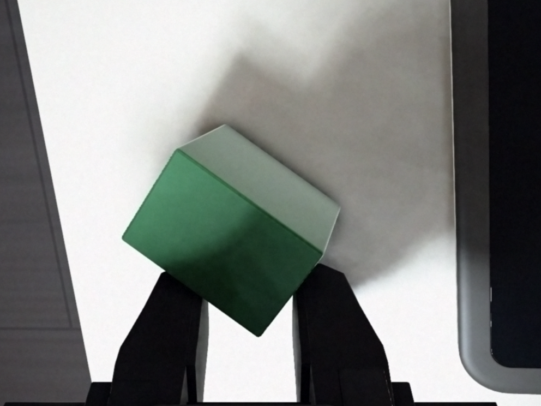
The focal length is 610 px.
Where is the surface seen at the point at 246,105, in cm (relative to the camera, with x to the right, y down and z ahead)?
(-0.6, -2.6, 16.0)

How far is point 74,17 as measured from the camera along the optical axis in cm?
16.3

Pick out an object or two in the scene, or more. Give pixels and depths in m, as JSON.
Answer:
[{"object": "green block", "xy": [216, 181], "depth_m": 0.127}]

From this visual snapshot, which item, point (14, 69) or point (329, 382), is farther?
point (14, 69)

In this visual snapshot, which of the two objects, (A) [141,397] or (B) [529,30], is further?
(B) [529,30]

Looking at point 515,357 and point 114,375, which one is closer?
point 114,375

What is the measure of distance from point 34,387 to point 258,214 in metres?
0.903

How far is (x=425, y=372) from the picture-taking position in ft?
0.554

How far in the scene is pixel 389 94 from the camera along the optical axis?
5.95 inches

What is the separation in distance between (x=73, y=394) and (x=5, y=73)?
1.537ft

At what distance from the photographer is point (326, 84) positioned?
0.504 feet

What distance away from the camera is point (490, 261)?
15.3cm

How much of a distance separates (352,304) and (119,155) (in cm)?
8.0

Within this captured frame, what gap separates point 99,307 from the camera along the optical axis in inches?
7.32

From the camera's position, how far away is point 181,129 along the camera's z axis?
0.165m

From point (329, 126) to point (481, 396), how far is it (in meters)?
0.085

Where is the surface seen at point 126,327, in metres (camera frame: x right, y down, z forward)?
(-0.044, 0.038, 0.186)

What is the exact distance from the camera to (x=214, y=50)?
0.157 metres
